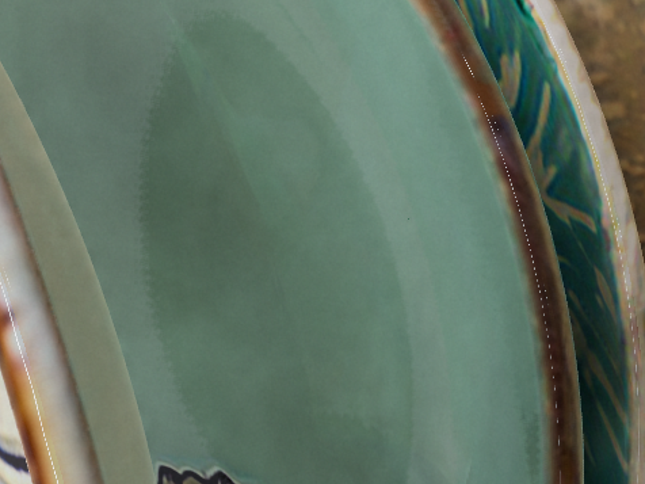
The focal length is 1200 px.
Less than 10 in between the lens and the spot at 575,427? Yes or no?
yes
Less than 2 in between the lens and the spot at 577,151? Yes or no?
no
Less than 3.5 in between the lens and the spot at 103,8? Yes or no?
no
Less than 2 in between the lens and the spot at 21,399? Yes or no?
no
Less than 10 in between the lens and the spot at 525,439? Yes or no?
yes
